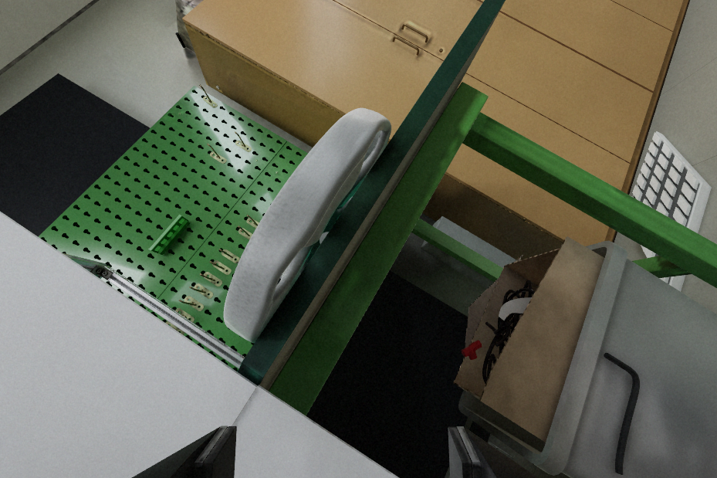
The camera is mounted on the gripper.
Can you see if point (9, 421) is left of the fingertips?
Yep
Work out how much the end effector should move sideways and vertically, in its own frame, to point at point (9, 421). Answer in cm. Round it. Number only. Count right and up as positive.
[-28, -6]
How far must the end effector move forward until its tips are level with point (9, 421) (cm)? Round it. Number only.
13
